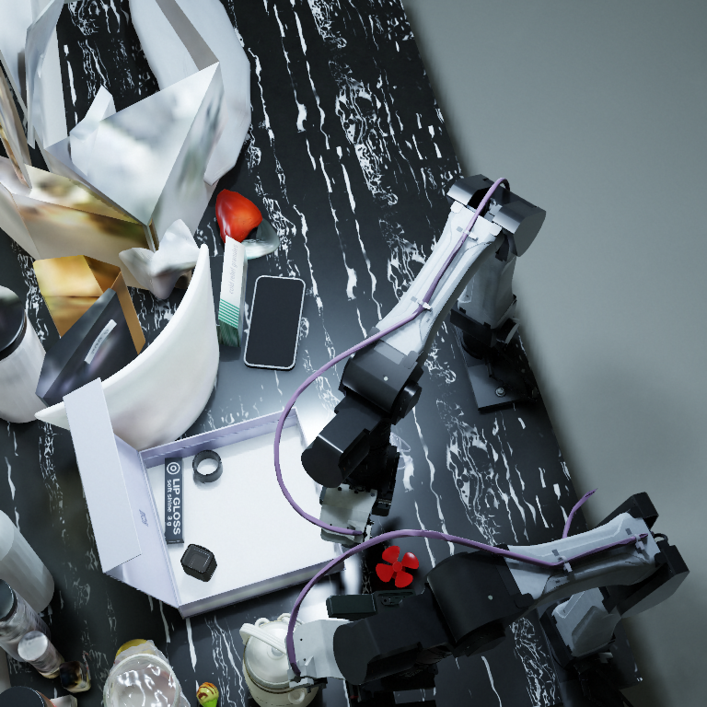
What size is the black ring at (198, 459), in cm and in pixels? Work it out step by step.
Actual span: about 4.4 cm
Edges: (202, 450), (212, 481)
Span in pixels = sqrt((212 - 202)^2 + (481 - 450)^2) = 33 px
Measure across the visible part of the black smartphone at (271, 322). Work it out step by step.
Actual span: about 7.5 cm
Edges: (249, 319), (299, 326)
Span in pixels = sqrt((299 - 249)^2 + (326 - 319)^2) = 50 px
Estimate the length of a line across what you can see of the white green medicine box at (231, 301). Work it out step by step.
Actual span: about 15.2 cm
Edges: (228, 346), (237, 241)
Span in pixels = sqrt((237 - 228)^2 + (346 - 241)^2) = 105 px
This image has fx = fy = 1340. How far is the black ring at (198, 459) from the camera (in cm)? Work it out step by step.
Depth = focal length * actual span / span in pixels = 1340 * 4.4 / 33 = 178.7 cm
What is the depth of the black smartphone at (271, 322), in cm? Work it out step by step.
Depth = focal length * actual span / span in pixels = 1340 * 7.5 / 50 = 201.0 cm
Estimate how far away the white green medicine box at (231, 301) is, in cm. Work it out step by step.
Depth = focal length * actual span / span in pixels = 1340 * 15.2 / 105 = 194.0 cm
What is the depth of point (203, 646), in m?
1.767
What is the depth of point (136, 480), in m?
1.771
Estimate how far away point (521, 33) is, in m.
2.756
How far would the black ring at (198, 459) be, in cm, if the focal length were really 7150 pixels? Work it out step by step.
Depth = focal length * actual span / span in pixels = 7150 * 4.4 / 33 = 953.3 cm
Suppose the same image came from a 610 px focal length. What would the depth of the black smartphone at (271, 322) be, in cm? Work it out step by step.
Depth = focal length * actual span / span in pixels = 610 * 7.5 / 50 = 91.5 cm
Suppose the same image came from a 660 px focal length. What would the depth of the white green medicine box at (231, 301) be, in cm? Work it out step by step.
Depth = focal length * actual span / span in pixels = 660 * 15.2 / 105 = 95.5 cm
